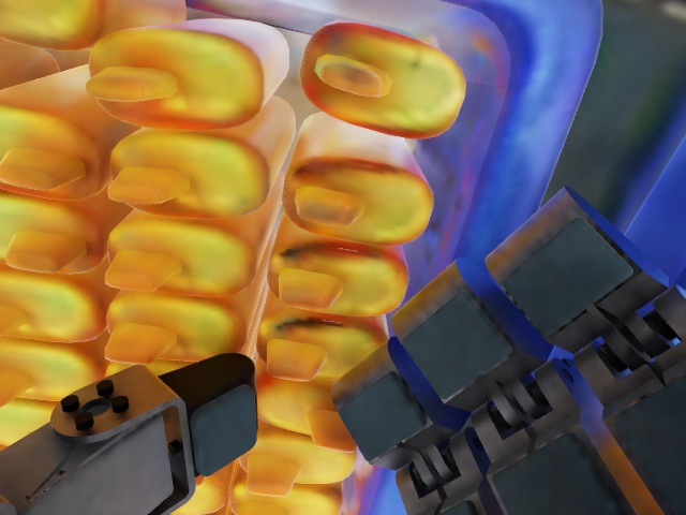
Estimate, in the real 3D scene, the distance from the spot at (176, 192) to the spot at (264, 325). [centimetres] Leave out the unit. 4.9
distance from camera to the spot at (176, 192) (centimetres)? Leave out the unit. 12.8
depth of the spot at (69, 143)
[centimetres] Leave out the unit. 12.7
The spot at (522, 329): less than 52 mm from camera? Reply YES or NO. NO.
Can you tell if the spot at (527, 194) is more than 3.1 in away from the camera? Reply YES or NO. YES.
